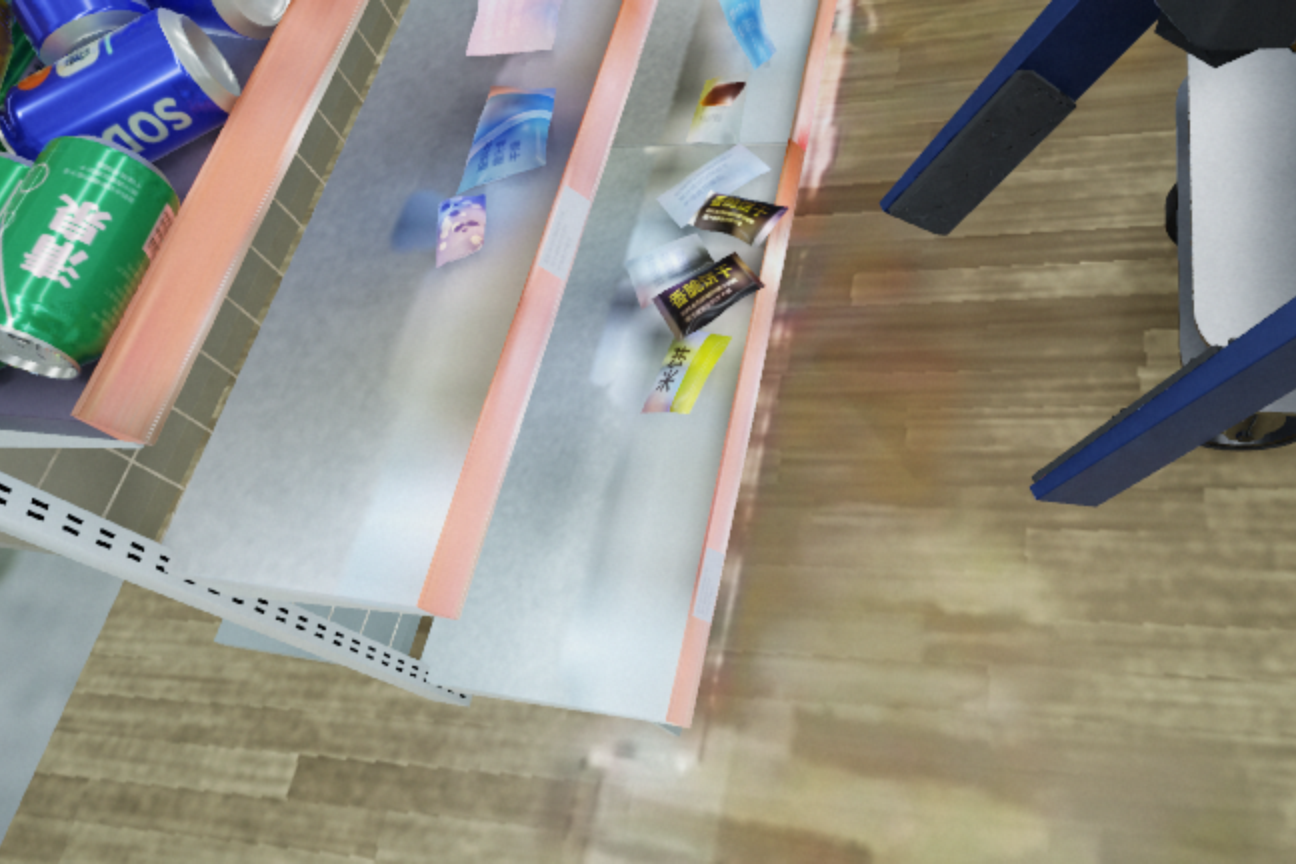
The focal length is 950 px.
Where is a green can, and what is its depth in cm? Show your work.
Pixel: (51, 263)
Edge pixels: (7, 363), (123, 146)
Span in the image = √((123 - 7)² + (363 - 146)²) = 246 px
Real span ≈ 12.6 cm
Distance from the camera = focal length · real span / span in the image = 950 · 12.6 / 246 = 48.7 cm
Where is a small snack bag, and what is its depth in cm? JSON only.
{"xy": [457, 229], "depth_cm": 92.7}
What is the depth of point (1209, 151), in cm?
107.3
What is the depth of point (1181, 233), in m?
1.129
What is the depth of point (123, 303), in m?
0.489
